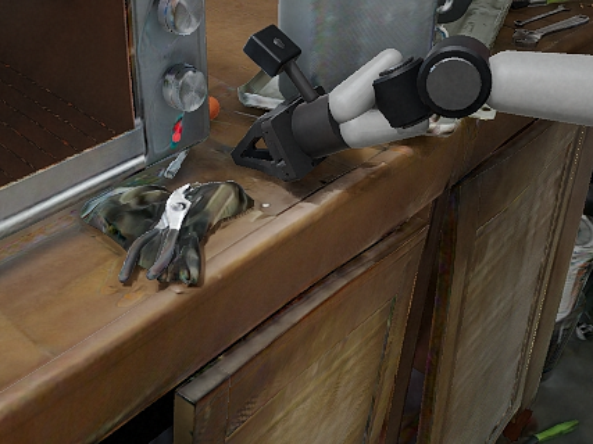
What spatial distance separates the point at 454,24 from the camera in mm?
1205

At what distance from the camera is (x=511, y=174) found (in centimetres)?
115.1

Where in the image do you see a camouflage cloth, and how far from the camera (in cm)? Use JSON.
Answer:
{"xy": [207, 214], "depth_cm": 76.7}

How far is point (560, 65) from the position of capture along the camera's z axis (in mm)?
690

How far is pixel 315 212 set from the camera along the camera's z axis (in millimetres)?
816

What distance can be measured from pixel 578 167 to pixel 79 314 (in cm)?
103.4

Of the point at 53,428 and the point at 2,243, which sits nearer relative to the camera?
the point at 53,428

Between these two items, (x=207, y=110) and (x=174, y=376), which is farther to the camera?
(x=207, y=110)

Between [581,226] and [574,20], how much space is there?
1.933 ft

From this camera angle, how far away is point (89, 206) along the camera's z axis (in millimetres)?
779

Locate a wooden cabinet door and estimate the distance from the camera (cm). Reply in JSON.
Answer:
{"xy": [353, 317], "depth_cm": 95.4}

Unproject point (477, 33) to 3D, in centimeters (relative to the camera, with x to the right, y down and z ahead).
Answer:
(25.7, -26.8, 117.2)

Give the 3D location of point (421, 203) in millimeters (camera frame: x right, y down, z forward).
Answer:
(149, -22, 979)

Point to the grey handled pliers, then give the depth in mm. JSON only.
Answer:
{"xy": [181, 211], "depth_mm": 766}

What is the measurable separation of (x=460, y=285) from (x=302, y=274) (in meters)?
0.40

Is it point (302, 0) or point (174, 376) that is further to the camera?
point (302, 0)

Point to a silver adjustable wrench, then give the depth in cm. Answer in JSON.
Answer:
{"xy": [531, 39], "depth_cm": 119.4}

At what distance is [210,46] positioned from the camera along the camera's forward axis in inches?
44.48

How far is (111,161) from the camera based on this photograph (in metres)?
0.75

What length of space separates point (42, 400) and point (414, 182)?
0.51m

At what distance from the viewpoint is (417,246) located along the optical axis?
40.68 inches
